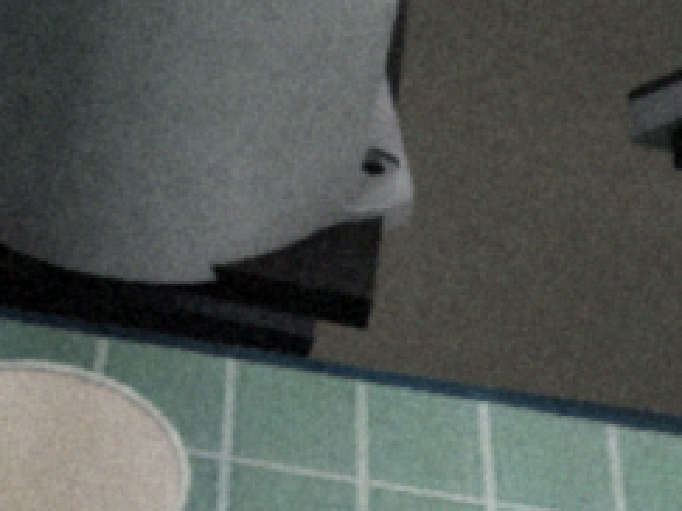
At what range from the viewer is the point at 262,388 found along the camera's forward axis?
734 mm

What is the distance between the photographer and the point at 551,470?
731mm

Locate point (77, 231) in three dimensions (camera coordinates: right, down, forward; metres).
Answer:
(-0.078, -0.007, 0.751)

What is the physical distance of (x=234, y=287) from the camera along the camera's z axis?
767 mm

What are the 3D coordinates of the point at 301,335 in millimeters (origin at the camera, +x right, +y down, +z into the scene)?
(-12, 24, 763)

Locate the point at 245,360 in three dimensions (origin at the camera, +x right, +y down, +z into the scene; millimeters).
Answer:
(-28, 31, 743)

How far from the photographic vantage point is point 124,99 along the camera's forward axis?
2.408 feet

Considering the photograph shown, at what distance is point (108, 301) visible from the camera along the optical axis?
0.761 meters

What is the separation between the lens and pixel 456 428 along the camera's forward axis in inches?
29.05

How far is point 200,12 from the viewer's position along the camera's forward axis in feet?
2.372

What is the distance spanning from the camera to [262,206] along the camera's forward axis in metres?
0.766

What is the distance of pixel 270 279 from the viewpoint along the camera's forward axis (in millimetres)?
764
